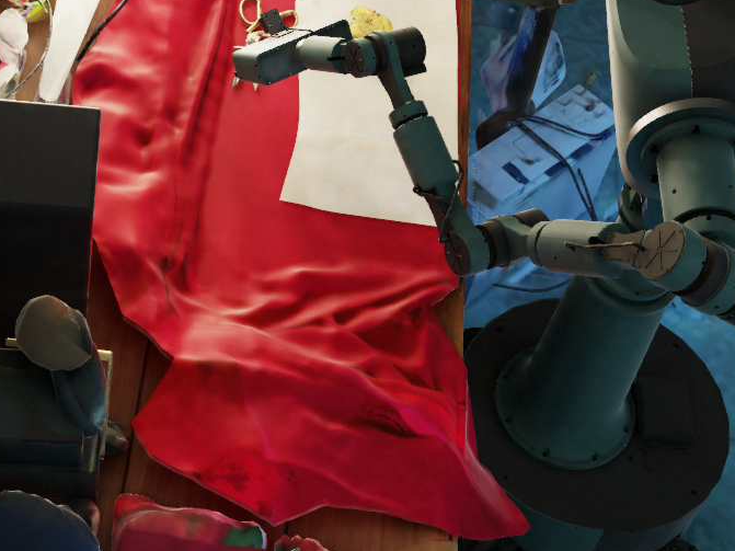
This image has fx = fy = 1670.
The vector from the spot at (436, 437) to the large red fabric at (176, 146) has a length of 0.57 meters.
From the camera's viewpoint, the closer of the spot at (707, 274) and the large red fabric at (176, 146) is the spot at (707, 274).
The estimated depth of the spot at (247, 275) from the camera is 2.26 meters.
